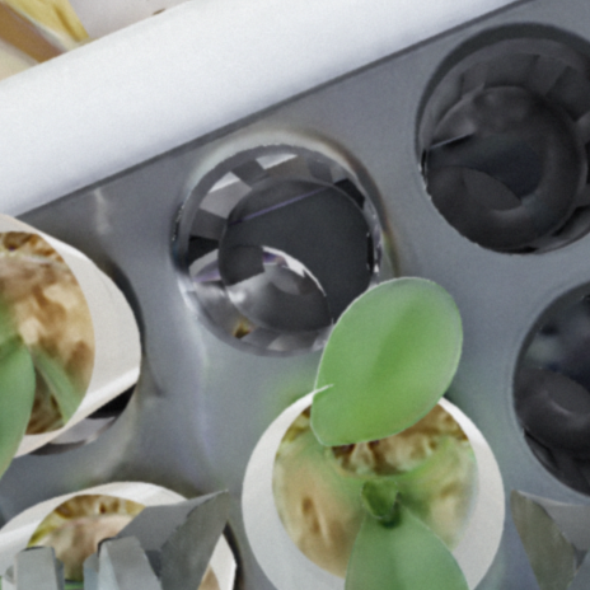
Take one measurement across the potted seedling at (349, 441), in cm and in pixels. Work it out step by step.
True size ≈ 6.9 cm
Edges: (259, 441), (485, 441)
Apparent size = 485 - 259 = 226 px
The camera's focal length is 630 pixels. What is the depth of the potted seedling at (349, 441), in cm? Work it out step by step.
Distance = focal length × true size / apparent size = 630 × 6.9 / 226 = 19.2 cm
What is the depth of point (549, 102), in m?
0.249
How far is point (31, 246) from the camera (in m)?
0.208
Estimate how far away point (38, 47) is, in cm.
26.1
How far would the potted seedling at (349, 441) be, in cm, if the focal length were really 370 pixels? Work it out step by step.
Distance = focal length × true size / apparent size = 370 × 6.9 / 226 = 11.3 cm
